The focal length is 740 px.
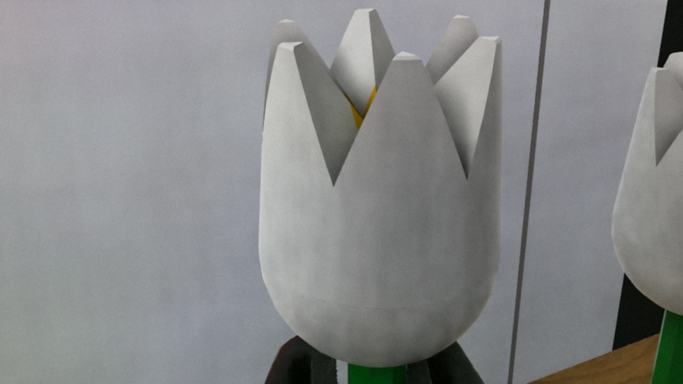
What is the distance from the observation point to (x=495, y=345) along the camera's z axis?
45.4 centimetres

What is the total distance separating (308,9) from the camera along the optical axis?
1.097 feet

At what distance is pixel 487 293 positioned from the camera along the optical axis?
83 millimetres

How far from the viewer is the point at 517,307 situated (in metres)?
0.448

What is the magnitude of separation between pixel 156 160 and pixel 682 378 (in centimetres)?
25.8

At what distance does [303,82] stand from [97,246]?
293mm

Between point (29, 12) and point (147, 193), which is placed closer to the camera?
point (29, 12)

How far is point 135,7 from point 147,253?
0.115 meters

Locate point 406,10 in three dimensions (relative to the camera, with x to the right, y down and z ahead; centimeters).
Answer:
(3.1, -8.7, 35.1)

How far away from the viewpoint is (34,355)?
350 mm

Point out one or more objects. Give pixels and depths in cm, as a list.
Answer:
- tulip [384,280]: 7.5 cm

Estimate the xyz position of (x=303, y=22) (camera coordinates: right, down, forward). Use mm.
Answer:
(-17, -77, 336)

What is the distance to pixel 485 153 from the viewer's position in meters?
0.075

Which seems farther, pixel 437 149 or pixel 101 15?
pixel 101 15

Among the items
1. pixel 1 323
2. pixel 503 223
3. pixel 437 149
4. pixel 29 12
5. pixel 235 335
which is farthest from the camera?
pixel 503 223

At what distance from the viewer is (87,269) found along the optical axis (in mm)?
343

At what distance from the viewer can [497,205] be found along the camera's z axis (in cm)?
8.1

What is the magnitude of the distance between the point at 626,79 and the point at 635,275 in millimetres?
326
